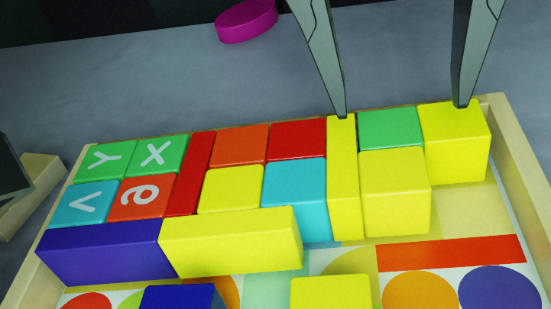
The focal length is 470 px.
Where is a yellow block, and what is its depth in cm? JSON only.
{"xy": [409, 192], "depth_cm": 19.3}
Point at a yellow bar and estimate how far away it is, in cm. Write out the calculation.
Position in the image: (219, 252)
Endpoints: (162, 250), (300, 236)
Size in pixels = sqrt((300 - 162)^2 + (250 - 236)^2) = 139 px
Real size: about 6.0 cm
Depth = focal length * real size / size in pixels = 470 * 6.0 / 139 = 20.3 cm
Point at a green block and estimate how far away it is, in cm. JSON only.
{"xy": [172, 146], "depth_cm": 24.5}
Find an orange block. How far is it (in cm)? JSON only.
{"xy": [249, 143], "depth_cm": 23.5}
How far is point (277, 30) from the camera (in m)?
0.392
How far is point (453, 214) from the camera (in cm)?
21.7
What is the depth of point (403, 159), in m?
0.206
